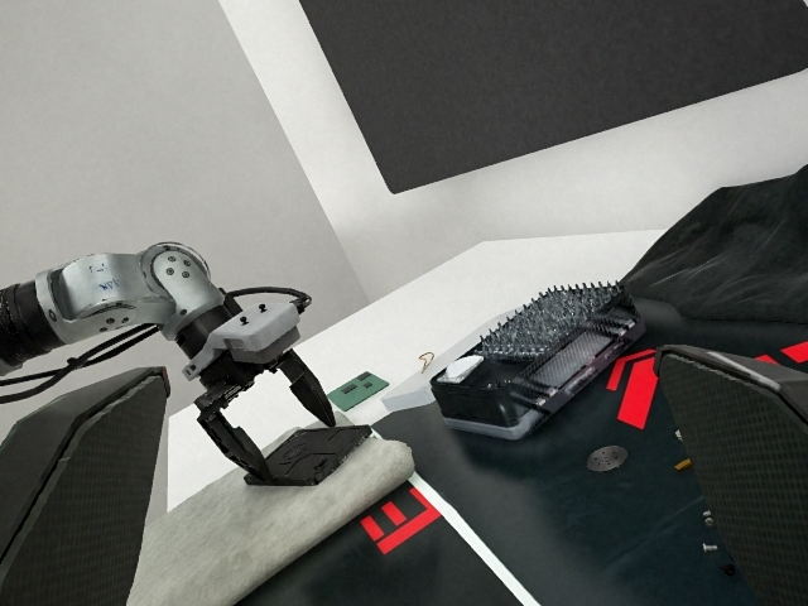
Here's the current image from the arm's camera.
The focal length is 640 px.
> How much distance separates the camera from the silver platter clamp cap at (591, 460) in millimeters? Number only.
363
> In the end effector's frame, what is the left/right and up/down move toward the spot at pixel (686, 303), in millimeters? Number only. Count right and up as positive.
(+235, -171)
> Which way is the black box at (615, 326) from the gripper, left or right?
right
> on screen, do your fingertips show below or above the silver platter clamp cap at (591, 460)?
above
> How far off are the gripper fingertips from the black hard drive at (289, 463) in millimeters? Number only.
440
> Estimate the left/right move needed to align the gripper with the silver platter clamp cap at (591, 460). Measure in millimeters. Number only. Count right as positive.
+116
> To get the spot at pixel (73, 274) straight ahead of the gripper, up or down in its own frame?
down
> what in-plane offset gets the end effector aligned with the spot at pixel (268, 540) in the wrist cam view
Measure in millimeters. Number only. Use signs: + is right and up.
(-78, -274)
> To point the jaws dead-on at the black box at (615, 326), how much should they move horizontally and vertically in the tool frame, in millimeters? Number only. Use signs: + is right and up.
(+174, -178)
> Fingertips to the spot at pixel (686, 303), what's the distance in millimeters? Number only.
433
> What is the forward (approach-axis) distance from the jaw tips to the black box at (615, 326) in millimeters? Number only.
303
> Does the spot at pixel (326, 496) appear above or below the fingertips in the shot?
below
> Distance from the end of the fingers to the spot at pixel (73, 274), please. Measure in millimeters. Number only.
442
